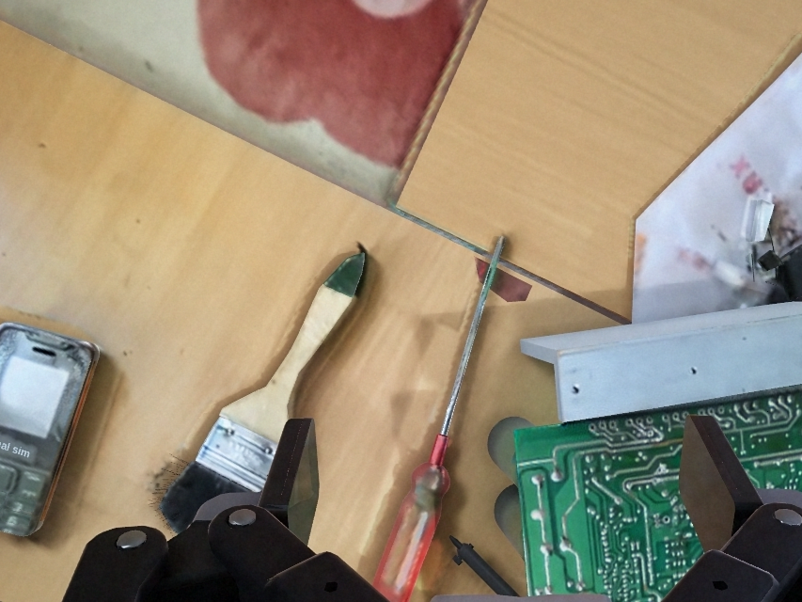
For the mobile phone at (7, 443) versus the paint brush at (242, 433), the item nearer the tool tip is the paint brush.
In the end effector's frame, the red clear handled screwdriver at (427, 505)'s up/down displacement from the approach line is 19.9 cm down.
The left-right offset of the red clear handled screwdriver at (427, 505) with respect to the end effector is 2.4 cm left.
